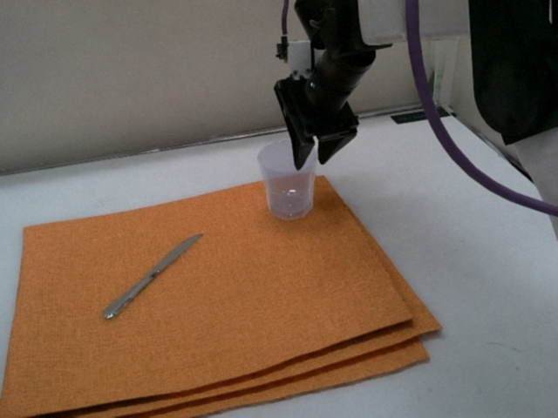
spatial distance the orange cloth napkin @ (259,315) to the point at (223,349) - 62 millimeters
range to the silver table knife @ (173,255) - 759 millimeters
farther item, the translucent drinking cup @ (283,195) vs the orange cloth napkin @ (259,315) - the translucent drinking cup
